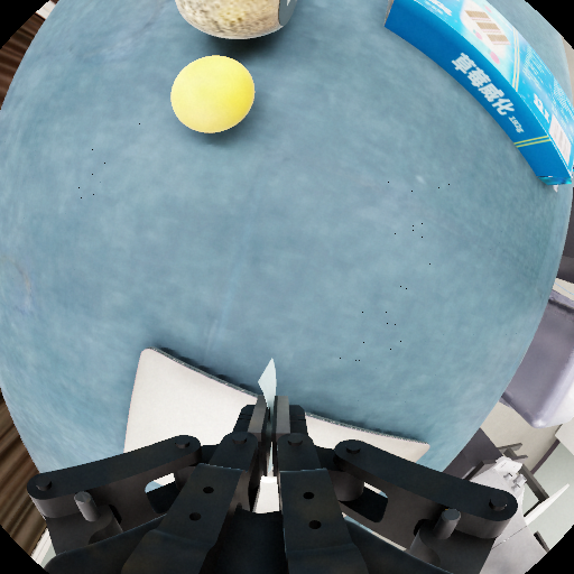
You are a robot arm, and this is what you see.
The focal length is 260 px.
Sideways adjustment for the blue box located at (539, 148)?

23cm to the right

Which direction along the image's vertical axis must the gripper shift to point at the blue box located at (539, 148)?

up

